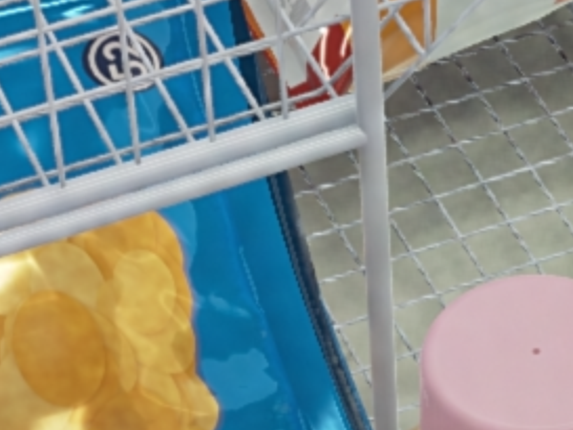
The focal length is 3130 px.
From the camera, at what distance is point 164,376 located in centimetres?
51.4

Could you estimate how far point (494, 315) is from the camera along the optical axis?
0.39 meters

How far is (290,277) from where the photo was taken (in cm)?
54.5

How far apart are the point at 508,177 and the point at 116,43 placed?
14.3 cm

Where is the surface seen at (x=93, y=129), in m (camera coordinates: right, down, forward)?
(-0.032, -0.014, 0.522)

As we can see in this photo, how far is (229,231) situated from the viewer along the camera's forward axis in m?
0.54

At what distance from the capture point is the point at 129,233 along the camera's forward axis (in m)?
0.52

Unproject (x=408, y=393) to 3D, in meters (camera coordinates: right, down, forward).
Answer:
(0.024, 0.035, 0.609)

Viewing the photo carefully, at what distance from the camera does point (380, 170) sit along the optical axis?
1.423 ft

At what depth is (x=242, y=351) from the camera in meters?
0.53

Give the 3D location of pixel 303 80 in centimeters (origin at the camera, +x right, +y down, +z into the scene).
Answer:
(0.3, -2.6, 61.1)

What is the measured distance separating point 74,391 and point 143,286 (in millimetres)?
24

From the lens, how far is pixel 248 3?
2.053ft

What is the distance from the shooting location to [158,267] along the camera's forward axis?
20.51 inches

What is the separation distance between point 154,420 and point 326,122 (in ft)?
0.32
